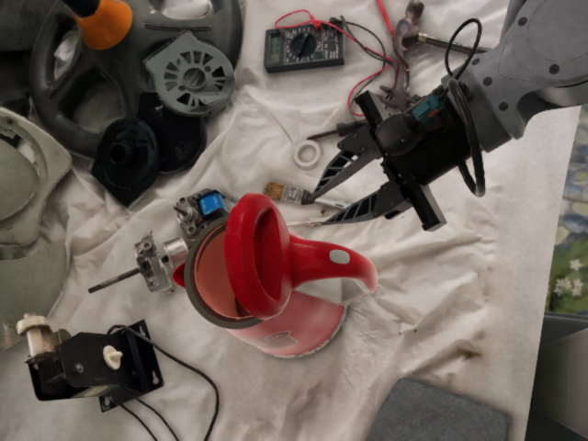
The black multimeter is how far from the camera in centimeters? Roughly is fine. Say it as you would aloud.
eighty-nine centimetres
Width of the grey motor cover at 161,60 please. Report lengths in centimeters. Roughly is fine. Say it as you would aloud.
thirteen centimetres
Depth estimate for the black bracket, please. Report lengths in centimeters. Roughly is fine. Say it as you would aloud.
seventy-five centimetres
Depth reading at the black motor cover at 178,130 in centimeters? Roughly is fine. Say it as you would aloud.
ninety-one centimetres
